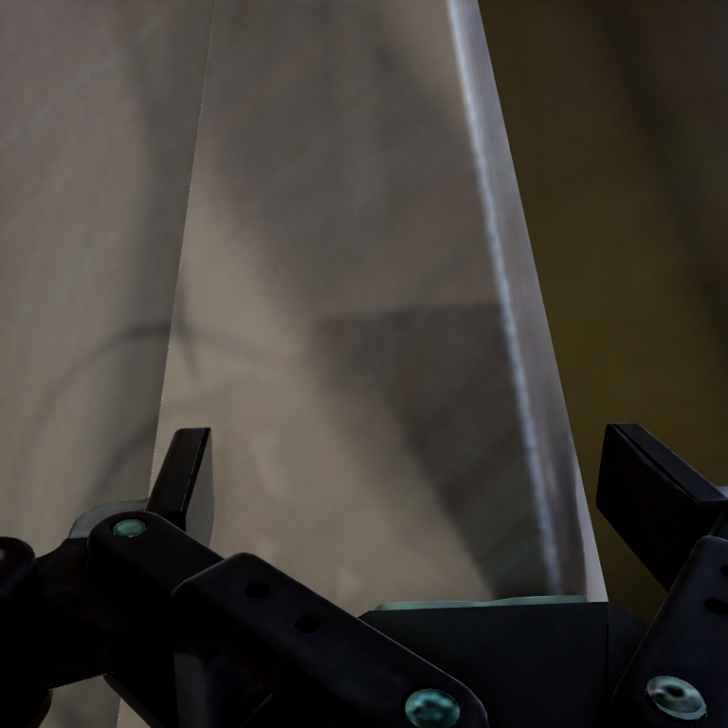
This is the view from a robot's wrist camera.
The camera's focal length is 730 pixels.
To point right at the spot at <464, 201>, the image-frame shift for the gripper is up.
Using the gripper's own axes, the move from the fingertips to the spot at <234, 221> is forty-one millimetres left, forty-two millimetres up and sixty-five millimetres forward.
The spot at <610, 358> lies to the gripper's right.
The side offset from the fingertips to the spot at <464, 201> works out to fifteen millimetres right.
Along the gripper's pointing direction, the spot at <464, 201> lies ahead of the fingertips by thirteen millimetres.
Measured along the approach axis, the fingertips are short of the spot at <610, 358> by three hundred fifty-six millimetres.
